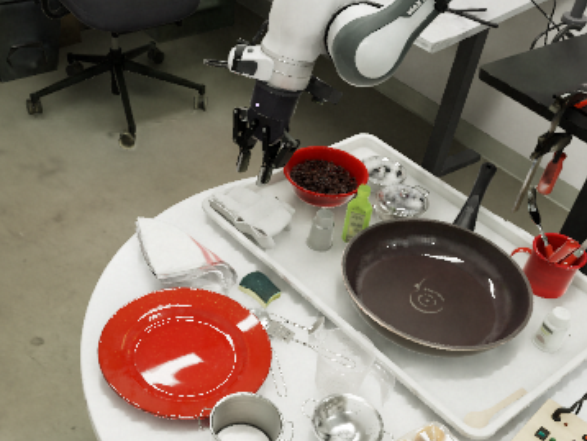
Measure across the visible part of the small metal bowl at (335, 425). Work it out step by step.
Actual span ≈ 8.8 cm
Edge pixels: (318, 439), (373, 407)
Span in the image = √((373 - 318)² + (439 - 407)²) = 64 px
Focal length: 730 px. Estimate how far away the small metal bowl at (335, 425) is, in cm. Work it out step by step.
Depth = focal length · actual span / span in the image = 730 · 8.8 / 64 = 100.4 cm
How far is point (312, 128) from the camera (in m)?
2.98
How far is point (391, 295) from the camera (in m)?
1.22
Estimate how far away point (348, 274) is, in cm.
122.3
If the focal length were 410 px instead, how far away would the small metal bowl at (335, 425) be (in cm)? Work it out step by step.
Depth = focal length · actual span / span in the image = 410 · 8.8 / 64 = 56.4 cm
